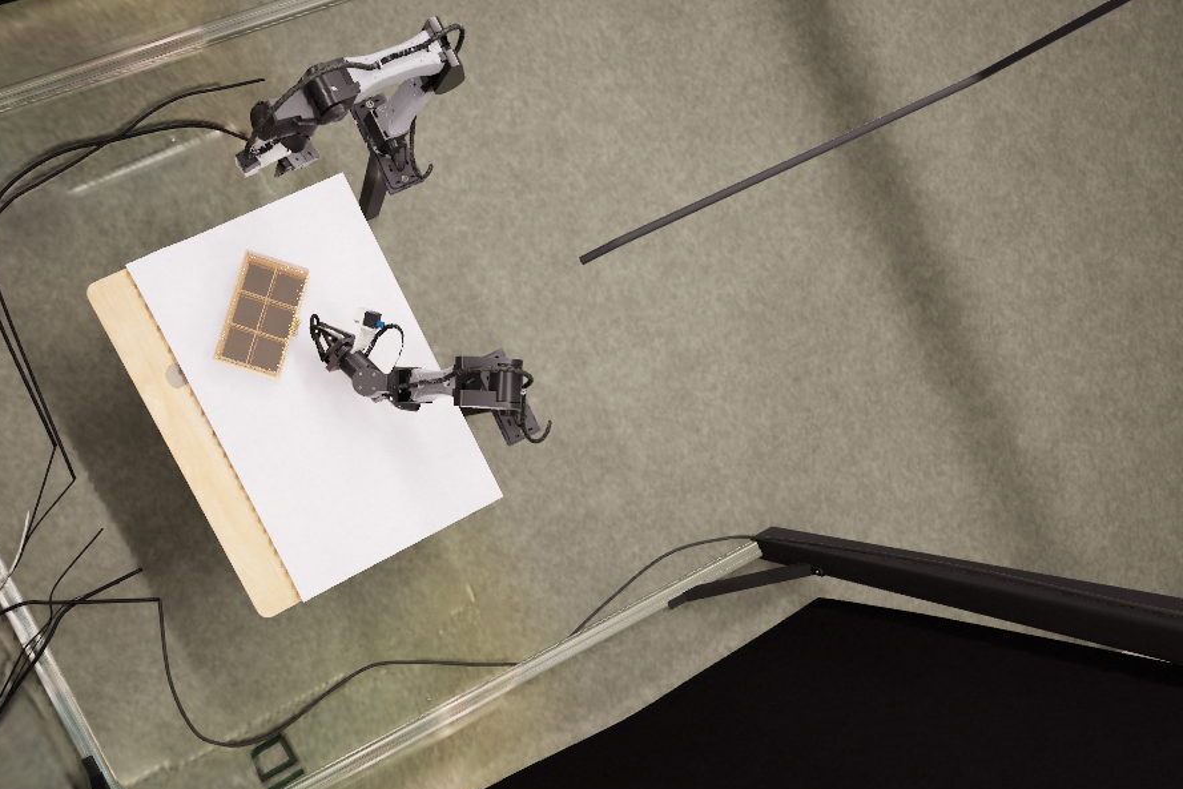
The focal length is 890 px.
Teleop here, how wide is the translucent brown storage box so I can set the jaws? I need it in m. Answer in a sentence.
Answer:
I'd put it at 0.14 metres.
How far is the translucent brown storage box from me, looking through this camera? I need it in m. Tell me briefly.
Answer:
Roughly 1.81 metres from the viewpoint.
